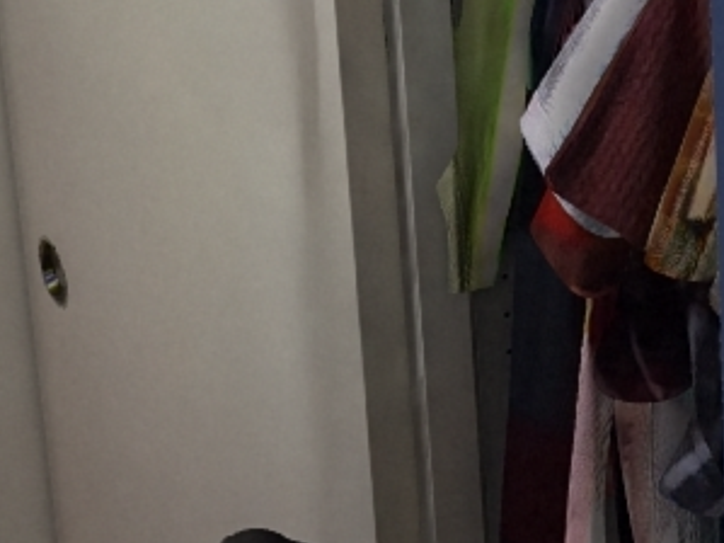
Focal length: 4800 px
nearer of the spot at pixel (90, 265) and the spot at pixel (691, 272): the spot at pixel (691, 272)
Euclidean the spot at pixel (487, 406)–the spot at pixel (478, 56): 0.3 m
measured depth of the spot at pixel (478, 56): 3.4 m
the spot at pixel (652, 216) distance from the spot at pixel (211, 512): 0.8 m
line length the spot at pixel (691, 272) to the spot at pixel (90, 265): 1.0 m
camera depth of the spot at pixel (487, 406): 3.6 m
